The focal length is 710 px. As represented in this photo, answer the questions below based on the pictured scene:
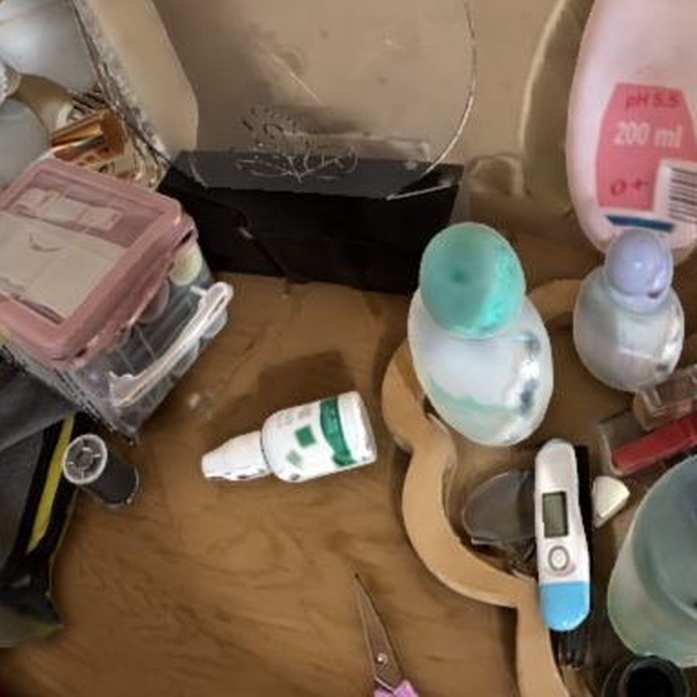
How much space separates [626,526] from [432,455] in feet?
0.283

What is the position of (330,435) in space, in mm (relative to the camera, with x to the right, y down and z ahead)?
(-8, 36, 291)

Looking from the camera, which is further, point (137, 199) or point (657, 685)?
point (137, 199)

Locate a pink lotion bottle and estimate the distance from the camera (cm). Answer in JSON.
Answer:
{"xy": [665, 155], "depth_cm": 26.9}

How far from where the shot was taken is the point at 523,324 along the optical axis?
0.233 metres

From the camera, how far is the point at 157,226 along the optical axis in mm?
311

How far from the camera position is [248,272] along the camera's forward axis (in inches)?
14.96

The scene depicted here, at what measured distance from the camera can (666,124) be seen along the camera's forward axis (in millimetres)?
259

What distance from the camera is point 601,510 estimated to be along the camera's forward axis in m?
0.259

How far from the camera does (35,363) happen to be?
1.115 feet

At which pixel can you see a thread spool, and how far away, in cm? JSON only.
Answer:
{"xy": [106, 477], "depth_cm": 31.0}

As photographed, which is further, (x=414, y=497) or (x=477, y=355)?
(x=414, y=497)

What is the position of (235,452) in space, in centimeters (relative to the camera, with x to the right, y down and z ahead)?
(-4.9, 4.4, 30.3)

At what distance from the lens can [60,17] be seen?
348 millimetres

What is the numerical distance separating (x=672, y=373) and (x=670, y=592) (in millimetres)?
124

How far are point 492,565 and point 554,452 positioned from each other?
0.169ft

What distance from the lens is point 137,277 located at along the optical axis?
304 millimetres

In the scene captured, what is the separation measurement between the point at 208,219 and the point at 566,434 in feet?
0.664

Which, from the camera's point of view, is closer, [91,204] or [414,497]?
[414,497]
